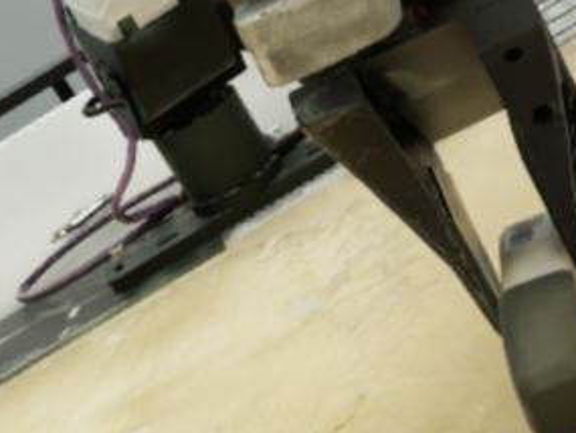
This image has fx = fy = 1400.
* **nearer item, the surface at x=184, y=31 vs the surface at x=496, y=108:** the surface at x=496, y=108
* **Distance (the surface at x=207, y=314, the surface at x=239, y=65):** 0.173 meters
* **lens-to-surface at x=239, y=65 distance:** 0.868 meters
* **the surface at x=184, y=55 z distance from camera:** 0.821 meters
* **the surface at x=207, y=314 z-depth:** 0.781 meters
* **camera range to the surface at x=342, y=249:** 0.756 meters
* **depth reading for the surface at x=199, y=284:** 0.831 meters
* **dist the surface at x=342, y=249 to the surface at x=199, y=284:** 0.114 meters
